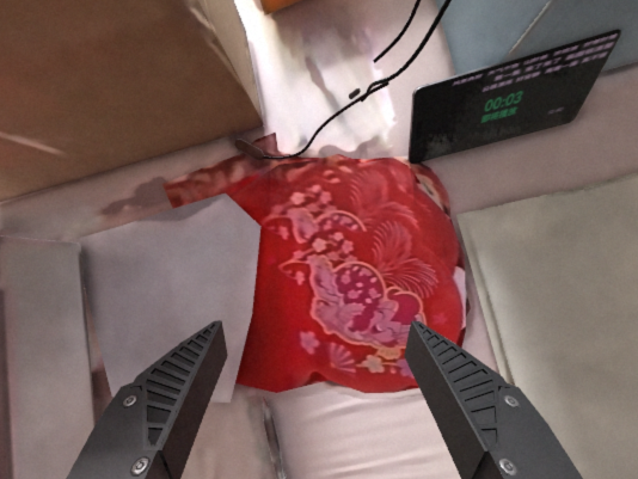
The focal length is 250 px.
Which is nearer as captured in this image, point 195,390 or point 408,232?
point 195,390

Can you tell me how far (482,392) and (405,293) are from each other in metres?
0.149

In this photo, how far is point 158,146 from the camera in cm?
27.9

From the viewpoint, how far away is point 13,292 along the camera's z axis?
8.39 inches

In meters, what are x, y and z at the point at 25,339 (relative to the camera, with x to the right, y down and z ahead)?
(-0.275, 0.095, 0.214)

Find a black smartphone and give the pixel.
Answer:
(443, 110)

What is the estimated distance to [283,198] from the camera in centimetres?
27.4

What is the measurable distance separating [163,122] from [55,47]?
0.289 ft

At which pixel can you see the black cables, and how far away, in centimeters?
[256, 154], 27.7 centimeters

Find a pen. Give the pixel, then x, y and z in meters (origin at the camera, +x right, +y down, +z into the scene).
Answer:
[278,462], at (-0.041, 0.226, 0.237)

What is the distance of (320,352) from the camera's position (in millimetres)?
251

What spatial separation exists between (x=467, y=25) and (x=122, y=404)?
0.366 meters

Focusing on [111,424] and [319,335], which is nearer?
[111,424]

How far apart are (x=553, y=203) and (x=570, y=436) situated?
0.679 ft

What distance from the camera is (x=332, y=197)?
0.883ft

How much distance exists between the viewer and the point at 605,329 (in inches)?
9.13

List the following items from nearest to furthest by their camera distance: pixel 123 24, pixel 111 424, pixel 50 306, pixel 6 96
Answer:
pixel 111 424 → pixel 123 24 → pixel 6 96 → pixel 50 306

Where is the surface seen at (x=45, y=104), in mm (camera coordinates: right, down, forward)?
(-222, -108, 196)

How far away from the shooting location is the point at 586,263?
240 mm

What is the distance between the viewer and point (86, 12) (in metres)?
0.148
